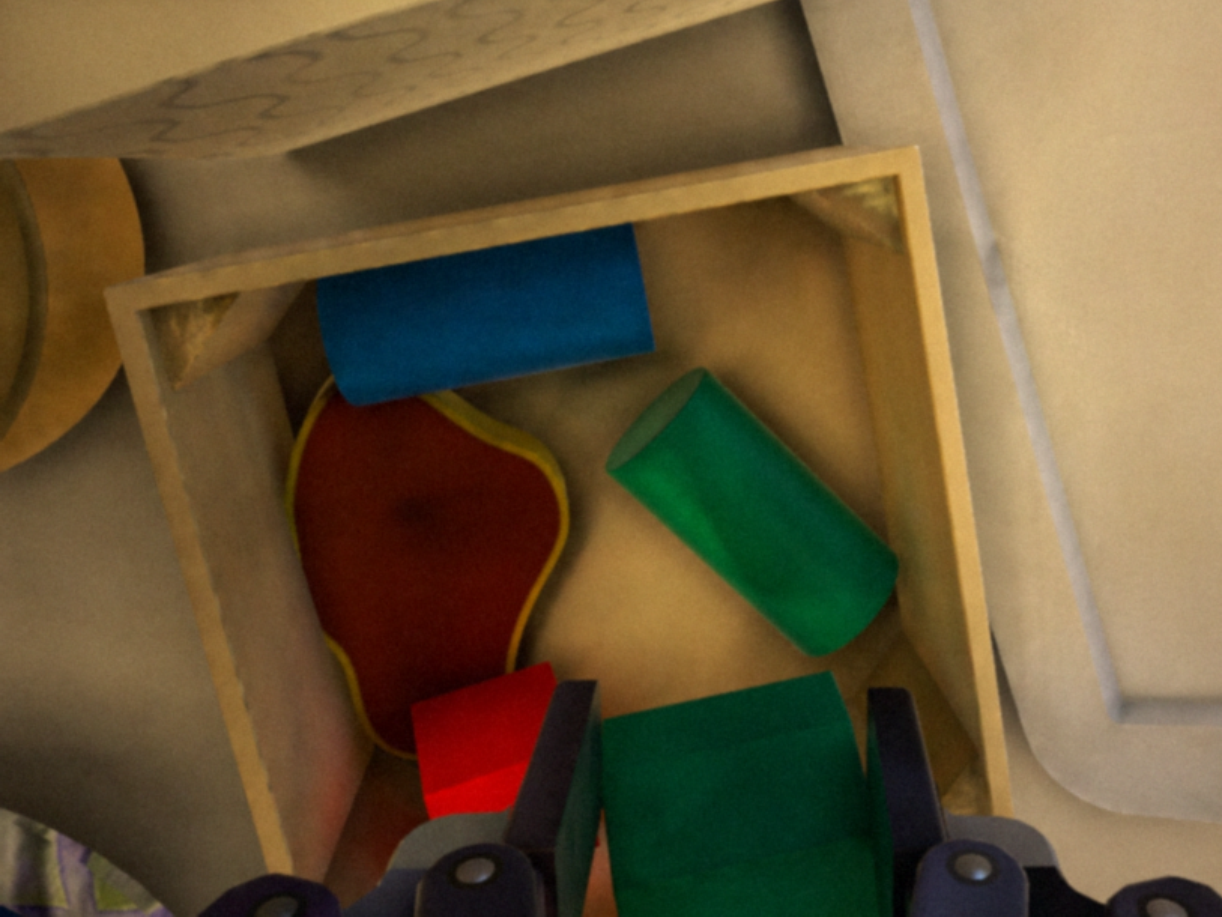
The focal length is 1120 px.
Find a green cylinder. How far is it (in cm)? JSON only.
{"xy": [767, 562], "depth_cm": 22.3}
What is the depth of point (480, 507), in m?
0.229
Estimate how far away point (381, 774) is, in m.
0.240
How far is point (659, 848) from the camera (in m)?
0.158
